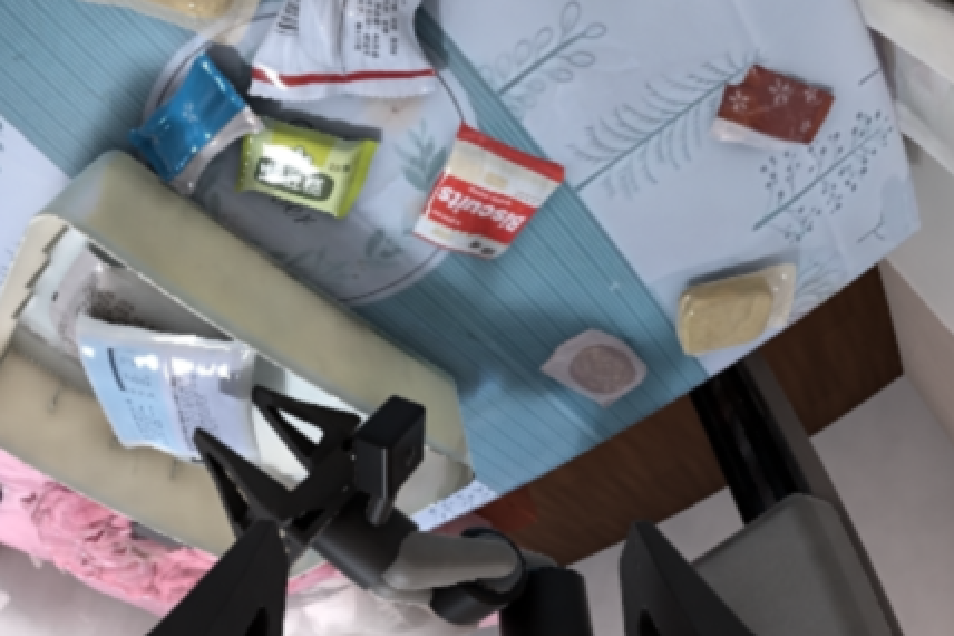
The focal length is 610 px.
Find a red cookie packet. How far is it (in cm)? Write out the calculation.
Location: (460, 213)
Edges: (438, 178), (530, 219)
Size in pixels = √((530 - 438)² + (219 - 178)²) = 101 px
True size ≈ 6.3 cm
Distance from the camera = focal length · true size / size in pixels = 610 · 6.3 / 101 = 38.0 cm
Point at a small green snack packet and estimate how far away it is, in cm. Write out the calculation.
Location: (286, 166)
Edges: (243, 153), (363, 181)
Size in pixels = √((363 - 243)² + (181 - 153)²) = 123 px
True size ≈ 7.2 cm
Distance from the camera = focal length · true size / size in pixels = 610 · 7.2 / 123 = 35.7 cm
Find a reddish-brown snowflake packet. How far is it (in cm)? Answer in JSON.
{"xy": [765, 117], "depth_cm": 34.4}
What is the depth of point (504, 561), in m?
0.343
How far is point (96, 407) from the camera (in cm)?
44.9
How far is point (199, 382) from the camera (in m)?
0.370
